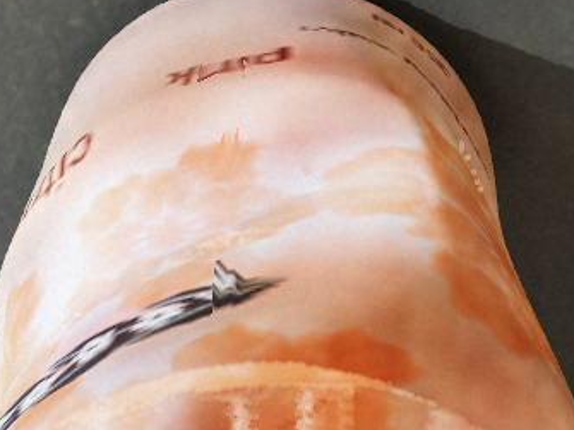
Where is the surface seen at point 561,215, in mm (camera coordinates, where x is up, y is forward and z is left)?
(0, 212, -44)

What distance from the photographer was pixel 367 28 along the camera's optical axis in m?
0.174

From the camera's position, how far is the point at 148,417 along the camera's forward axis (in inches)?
4.00

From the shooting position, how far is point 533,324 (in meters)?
0.129

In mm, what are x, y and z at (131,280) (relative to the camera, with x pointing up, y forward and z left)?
(-6, 128, 15)

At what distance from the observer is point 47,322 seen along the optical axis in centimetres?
13.5

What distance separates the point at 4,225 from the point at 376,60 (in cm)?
8.4

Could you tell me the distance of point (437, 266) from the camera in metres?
0.119

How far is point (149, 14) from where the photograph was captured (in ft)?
0.611

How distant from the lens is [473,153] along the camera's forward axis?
0.170m

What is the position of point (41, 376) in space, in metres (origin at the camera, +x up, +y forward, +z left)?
(-0.014, 0.119, 0.022)

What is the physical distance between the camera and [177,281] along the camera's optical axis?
121 mm

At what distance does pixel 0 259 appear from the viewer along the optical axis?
0.222 meters

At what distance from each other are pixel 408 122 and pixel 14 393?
49 mm
